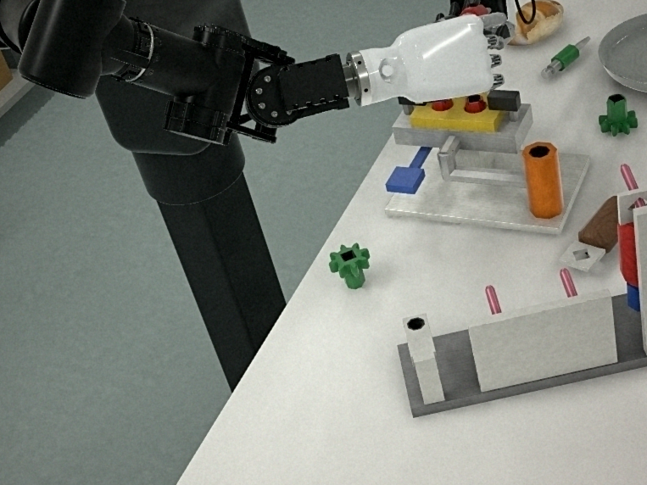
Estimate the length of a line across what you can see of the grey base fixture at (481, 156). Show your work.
Real span ≈ 19.9 cm
Edges: (419, 149), (587, 168)
Span in the image = √((587 - 419)² + (168 - 149)²) = 169 px
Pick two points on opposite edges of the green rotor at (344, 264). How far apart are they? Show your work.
Real span ≈ 4.4 cm
Edges: (329, 263), (368, 267)
Span in the image = √((368 - 329)² + (267 - 263)²) = 39 px
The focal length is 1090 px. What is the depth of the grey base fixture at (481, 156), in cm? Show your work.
Depth = focal length × real span / span in the image = 1090 × 19.9 / 169 = 128.3 cm
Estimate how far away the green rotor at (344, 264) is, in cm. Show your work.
Depth = focal length × real span / span in the image = 1090 × 4.4 / 39 = 123.0 cm
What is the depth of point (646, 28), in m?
1.50
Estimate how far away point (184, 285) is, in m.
2.52
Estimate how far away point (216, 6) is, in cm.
138.2
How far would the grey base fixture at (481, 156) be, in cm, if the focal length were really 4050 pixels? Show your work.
Depth = focal length × real span / span in the image = 4050 × 19.9 / 169 = 476.9 cm
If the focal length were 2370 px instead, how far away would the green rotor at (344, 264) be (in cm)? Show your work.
Depth = focal length × real span / span in the image = 2370 × 4.4 / 39 = 267.4 cm
